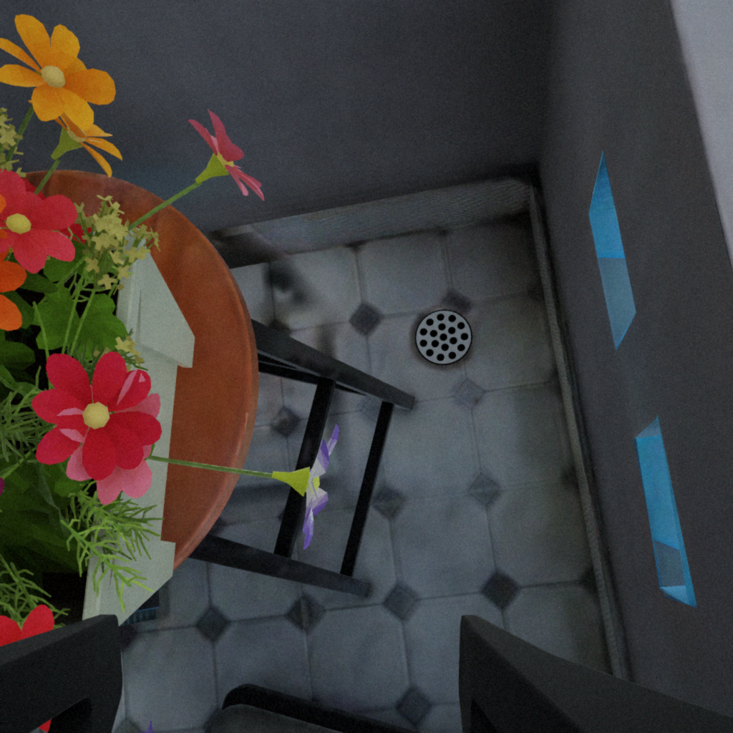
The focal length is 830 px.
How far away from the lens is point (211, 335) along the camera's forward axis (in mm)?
509

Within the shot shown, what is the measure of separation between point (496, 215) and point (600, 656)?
2.050 feet

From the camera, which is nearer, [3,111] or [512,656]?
[512,656]

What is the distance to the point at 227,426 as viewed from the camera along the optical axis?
49.5 centimetres

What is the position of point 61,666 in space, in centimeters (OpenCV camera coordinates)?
(-4.1, 4.0, 11.1)

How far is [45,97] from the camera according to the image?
227 mm

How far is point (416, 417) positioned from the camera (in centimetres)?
119.1

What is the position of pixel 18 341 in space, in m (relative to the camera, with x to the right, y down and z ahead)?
(-0.152, -0.011, 0.360)

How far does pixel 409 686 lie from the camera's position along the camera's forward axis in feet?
3.660

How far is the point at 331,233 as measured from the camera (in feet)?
3.951

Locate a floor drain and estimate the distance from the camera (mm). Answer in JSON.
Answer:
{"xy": [455, 340], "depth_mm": 1204}

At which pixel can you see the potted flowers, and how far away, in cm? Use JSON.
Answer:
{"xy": [58, 530], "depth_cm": 30.5}

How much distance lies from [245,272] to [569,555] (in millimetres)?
633

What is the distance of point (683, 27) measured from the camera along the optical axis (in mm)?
373

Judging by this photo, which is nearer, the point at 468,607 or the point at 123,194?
the point at 123,194

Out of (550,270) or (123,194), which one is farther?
(550,270)

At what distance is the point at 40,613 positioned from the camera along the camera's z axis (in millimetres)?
220

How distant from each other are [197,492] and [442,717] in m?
0.753

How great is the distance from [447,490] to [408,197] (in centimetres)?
41.1
